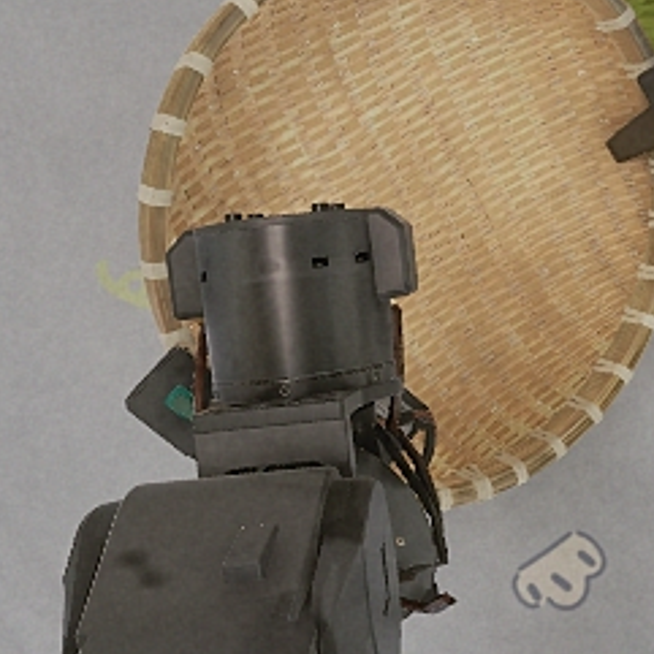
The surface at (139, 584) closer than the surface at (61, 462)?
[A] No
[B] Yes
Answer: [B] Yes
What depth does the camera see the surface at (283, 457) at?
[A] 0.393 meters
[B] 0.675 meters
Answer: [A] 0.393 meters
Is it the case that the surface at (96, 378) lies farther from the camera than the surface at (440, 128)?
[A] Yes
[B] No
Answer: [A] Yes
